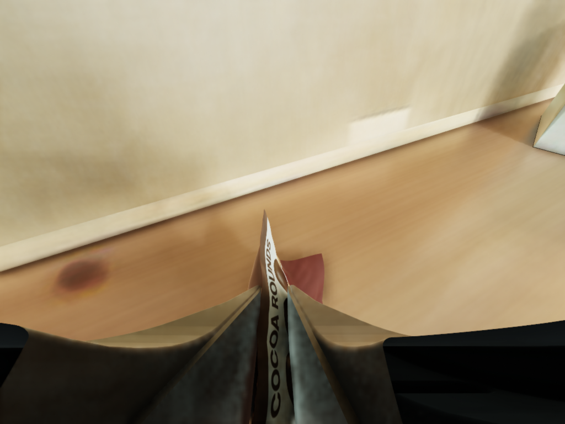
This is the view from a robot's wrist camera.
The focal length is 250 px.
pixel (218,207) camera depth (meters): 0.21
pixel (121,288) observed depth (meters): 0.16
deeper of pixel (180,19) and pixel (474,146): pixel (474,146)
pixel (218,64) distance from viewpoint (meters): 0.15
distant one of pixel (213,68), pixel (501,415): pixel (213,68)
direct distance pixel (218,64)–pixel (121,288) (meters): 0.15
